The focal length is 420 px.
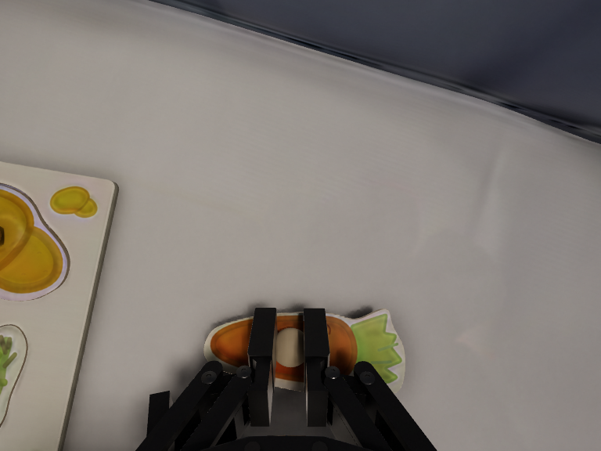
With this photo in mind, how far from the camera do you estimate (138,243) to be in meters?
0.177

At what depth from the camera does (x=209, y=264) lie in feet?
0.577

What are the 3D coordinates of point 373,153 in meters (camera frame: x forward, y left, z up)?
(0.181, -0.032, 0.031)

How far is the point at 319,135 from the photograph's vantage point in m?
0.182

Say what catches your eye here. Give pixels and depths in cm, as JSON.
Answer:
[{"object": "vegetable puzzle board", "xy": [66, 312], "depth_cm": 16.8}]

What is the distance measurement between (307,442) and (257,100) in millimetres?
137

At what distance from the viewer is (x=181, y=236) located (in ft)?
0.581

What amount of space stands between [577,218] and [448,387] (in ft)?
0.296

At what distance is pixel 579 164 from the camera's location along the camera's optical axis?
0.592ft

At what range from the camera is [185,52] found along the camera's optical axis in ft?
0.609

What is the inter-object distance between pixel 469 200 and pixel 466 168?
1.4 centimetres

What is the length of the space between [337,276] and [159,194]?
8.4 cm

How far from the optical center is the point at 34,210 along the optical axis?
172 mm

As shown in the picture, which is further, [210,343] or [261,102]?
[261,102]

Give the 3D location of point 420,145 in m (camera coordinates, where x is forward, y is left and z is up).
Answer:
(0.181, -0.052, 0.035)

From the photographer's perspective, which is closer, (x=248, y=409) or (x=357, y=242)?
(x=248, y=409)

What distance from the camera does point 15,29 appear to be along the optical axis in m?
0.187

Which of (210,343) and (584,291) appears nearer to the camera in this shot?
(210,343)
